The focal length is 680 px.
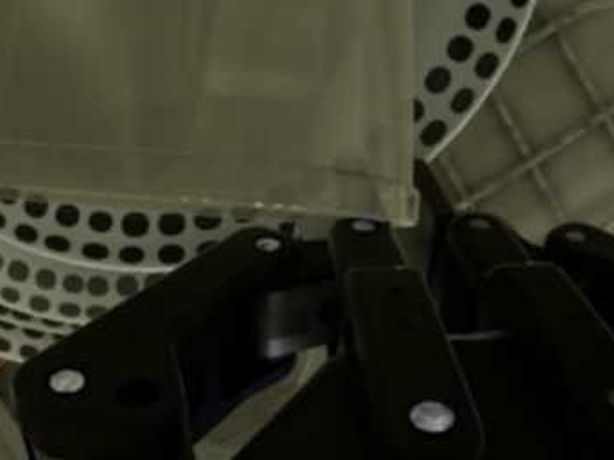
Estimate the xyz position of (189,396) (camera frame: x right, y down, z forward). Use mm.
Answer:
(-19, 28, 110)

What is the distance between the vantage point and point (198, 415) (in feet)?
0.354

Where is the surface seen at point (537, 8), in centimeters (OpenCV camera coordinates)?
(10.5, -9.8, 28.5)

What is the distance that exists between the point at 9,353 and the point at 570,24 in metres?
0.278

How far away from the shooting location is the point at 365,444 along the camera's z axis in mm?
79

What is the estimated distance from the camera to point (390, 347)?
86 mm

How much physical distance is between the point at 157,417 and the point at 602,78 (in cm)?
27.8

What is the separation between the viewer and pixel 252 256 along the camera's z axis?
4.59 inches

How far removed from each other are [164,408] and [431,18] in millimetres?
156

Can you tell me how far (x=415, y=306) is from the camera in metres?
0.094

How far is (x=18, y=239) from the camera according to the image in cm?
20.7

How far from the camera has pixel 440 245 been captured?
0.448ft

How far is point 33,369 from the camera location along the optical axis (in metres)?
0.084

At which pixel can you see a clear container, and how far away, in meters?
(203, 13), 0.105 meters

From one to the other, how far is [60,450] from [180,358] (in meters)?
0.024
